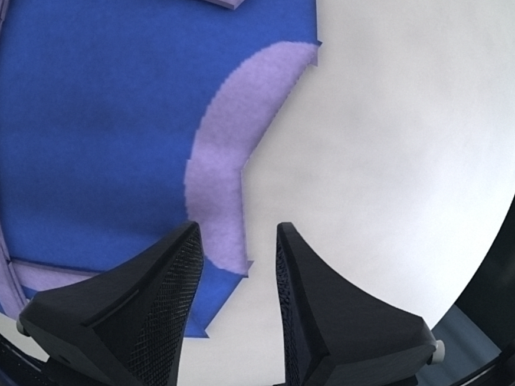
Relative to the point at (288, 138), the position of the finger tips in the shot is lower.
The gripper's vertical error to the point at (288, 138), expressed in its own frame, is 38 millimetres up.
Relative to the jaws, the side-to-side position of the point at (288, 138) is 22 millimetres right.
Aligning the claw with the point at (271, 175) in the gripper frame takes 14 millimetres right and 20 millimetres up.
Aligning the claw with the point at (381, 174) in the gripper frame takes 84 millimetres right and 14 millimetres up.
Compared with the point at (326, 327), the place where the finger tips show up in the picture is higher.
